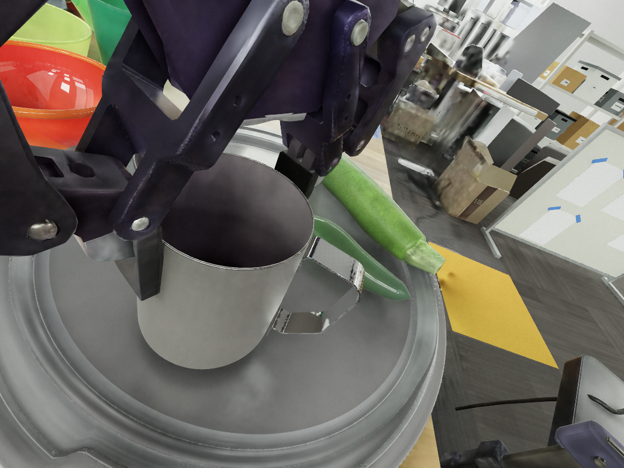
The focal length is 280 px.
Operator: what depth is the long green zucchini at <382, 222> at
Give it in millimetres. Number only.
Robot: 269
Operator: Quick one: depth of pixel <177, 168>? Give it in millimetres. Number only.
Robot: 66
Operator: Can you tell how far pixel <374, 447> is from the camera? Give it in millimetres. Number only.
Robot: 152
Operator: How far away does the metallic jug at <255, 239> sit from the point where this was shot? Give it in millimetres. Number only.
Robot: 171
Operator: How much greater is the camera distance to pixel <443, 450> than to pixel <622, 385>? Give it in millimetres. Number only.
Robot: 670
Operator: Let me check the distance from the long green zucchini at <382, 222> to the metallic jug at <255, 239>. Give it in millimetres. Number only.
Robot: 140
